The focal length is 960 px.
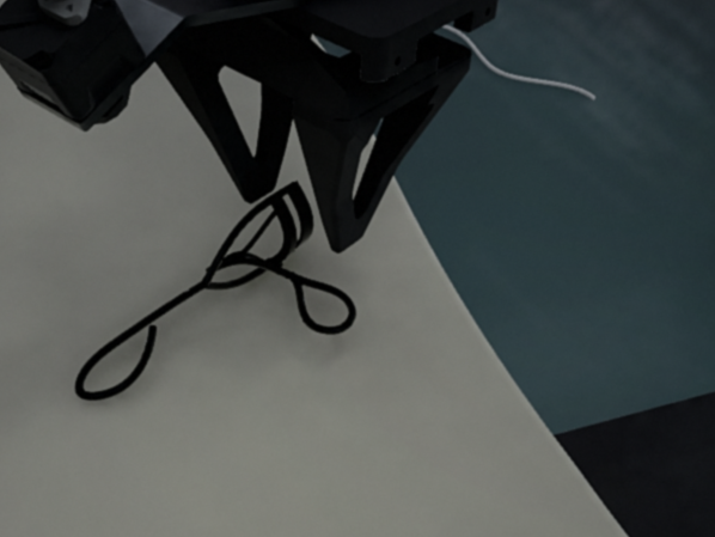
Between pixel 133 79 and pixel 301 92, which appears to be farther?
pixel 301 92

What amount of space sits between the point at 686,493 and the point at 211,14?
2.715ft

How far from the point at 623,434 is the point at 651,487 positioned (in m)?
0.068

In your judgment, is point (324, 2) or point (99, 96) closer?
point (99, 96)

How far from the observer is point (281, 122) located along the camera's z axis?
35.5 centimetres

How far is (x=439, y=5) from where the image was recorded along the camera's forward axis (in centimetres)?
26.9

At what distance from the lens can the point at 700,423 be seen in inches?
39.73

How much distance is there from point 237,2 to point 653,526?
78.5 cm

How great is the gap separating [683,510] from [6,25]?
85.0 centimetres

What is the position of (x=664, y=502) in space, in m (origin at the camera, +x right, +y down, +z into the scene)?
(0.299, 0.228, 0.924)

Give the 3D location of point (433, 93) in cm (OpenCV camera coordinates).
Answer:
(2.4, -5.5, 30.5)

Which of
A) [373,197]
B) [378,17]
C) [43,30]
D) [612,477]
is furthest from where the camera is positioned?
[612,477]

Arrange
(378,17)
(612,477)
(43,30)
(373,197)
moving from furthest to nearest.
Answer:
1. (612,477)
2. (373,197)
3. (378,17)
4. (43,30)

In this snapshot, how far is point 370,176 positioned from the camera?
1.093 ft

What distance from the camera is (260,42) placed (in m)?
0.280

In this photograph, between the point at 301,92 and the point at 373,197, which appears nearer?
the point at 301,92

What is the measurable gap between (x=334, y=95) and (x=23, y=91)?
8.1 centimetres

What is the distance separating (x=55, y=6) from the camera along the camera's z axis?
0.222 metres

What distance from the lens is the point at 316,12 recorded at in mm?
260

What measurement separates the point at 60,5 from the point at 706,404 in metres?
0.948

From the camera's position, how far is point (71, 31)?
8.69 inches

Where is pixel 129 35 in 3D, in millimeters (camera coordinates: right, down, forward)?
(-55, -56, 234)

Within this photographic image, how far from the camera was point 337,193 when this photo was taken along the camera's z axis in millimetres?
305
